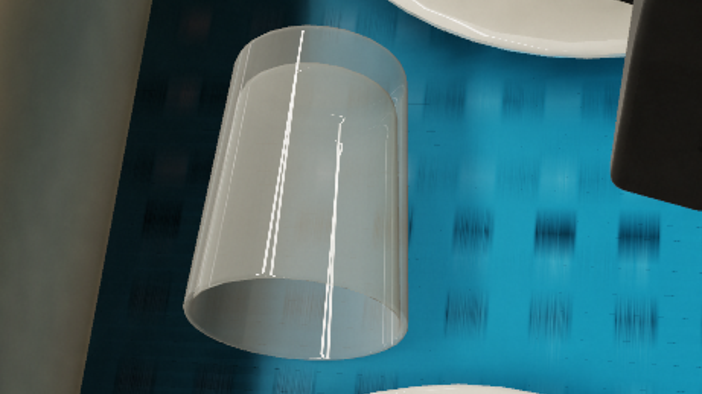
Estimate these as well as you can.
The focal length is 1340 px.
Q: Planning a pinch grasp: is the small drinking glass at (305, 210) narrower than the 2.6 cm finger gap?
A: No
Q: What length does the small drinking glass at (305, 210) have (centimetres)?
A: It's 7.5 cm long.
